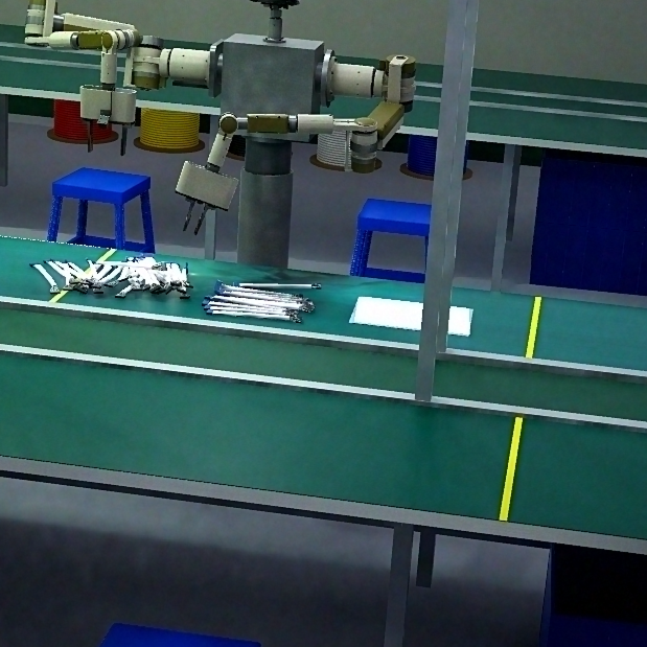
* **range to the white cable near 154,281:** 4.4 m
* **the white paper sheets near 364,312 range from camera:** 4.4 m
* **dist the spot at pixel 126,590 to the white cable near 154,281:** 0.8 m
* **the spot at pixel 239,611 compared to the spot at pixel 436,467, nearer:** the spot at pixel 436,467
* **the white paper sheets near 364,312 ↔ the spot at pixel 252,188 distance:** 0.7 m
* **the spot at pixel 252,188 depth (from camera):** 4.9 m
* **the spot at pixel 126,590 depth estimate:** 4.4 m
